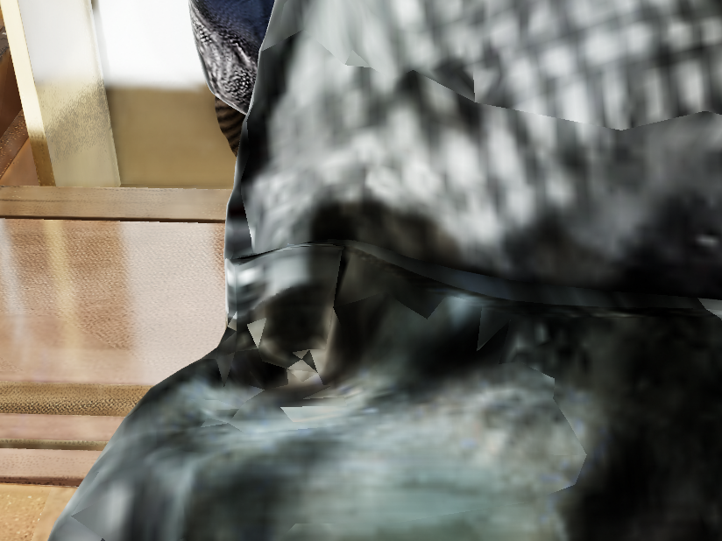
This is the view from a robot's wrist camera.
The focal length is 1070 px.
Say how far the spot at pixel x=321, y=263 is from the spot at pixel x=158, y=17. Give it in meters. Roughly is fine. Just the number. 0.74
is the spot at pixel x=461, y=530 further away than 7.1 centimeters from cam yes
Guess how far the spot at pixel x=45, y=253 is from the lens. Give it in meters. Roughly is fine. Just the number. 0.66
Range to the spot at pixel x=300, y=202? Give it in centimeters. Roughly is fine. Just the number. 16
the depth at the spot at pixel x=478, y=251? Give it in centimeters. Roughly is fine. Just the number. 15
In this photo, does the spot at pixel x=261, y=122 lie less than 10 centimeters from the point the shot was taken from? no
